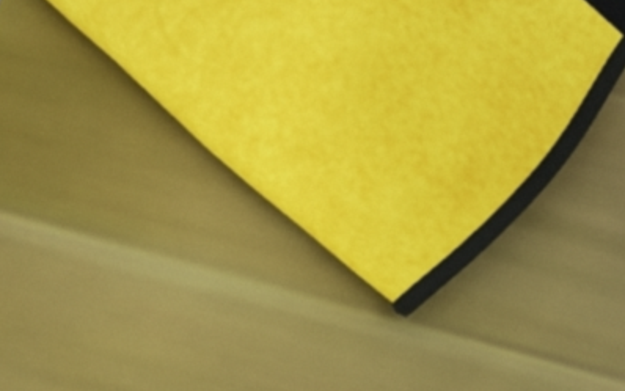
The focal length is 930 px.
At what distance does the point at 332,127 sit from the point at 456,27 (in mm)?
45

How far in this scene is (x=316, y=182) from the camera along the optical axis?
24.6 centimetres

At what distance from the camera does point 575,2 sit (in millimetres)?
261

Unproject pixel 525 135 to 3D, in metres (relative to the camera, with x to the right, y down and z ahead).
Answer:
(0.057, -0.016, 0.251)

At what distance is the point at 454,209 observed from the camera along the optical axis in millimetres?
246

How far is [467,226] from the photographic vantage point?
245 mm

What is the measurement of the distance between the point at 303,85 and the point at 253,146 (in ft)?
0.07

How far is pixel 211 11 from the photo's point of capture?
25.6cm

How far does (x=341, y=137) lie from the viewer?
0.25 m

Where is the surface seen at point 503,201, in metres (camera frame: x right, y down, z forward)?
(0.050, 0.002, 0.247)

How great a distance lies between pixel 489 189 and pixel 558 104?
0.102ft

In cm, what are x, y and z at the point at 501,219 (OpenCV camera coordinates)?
(4.9, 0.6, 24.4)

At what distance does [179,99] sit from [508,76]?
3.52 inches

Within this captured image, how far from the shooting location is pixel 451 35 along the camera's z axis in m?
0.26

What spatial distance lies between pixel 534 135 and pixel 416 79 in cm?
3.5

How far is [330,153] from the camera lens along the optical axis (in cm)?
24.8

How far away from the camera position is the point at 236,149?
0.25m

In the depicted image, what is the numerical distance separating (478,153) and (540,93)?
0.081 feet
